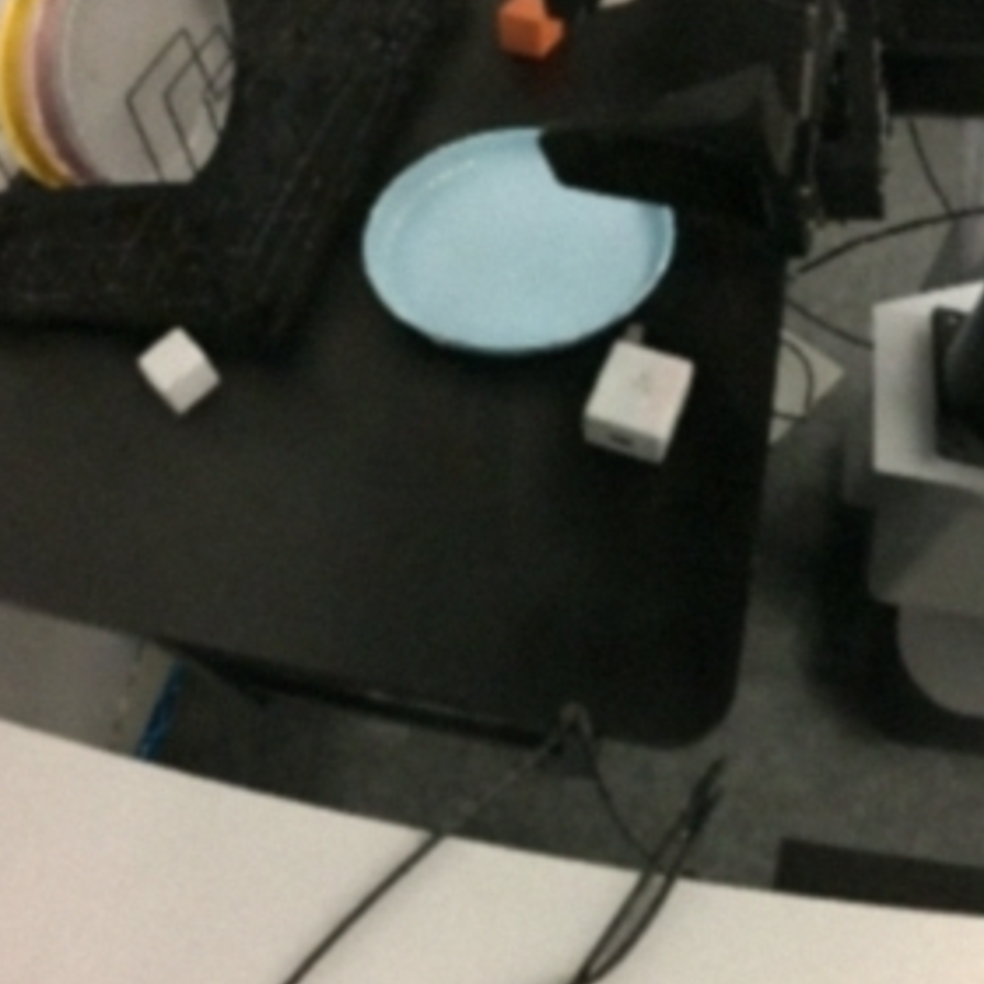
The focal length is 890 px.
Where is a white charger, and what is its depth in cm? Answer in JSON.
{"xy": [639, 386], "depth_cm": 44.3}
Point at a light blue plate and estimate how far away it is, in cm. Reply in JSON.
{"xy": [495, 246], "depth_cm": 50.4}
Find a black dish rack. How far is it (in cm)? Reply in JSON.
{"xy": [246, 201], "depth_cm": 51.4}
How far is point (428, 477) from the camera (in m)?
0.457
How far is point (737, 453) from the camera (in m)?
0.462
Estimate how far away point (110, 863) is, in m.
0.306
